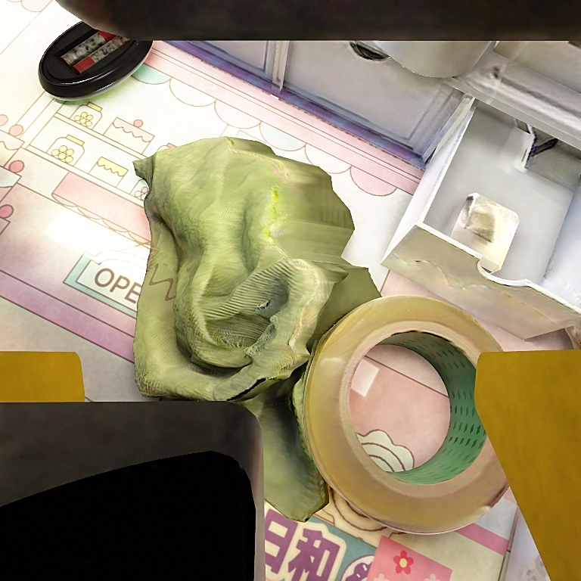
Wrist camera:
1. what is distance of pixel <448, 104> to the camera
Roughly 25 cm.
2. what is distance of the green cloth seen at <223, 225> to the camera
Roughly 23 cm.
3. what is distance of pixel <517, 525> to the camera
Roughly 24 cm.
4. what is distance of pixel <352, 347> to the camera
Roughly 21 cm.
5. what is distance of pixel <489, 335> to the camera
Roughly 23 cm.
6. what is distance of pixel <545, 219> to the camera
Roughly 29 cm.
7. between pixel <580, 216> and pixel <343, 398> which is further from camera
Pixel <580, 216>.
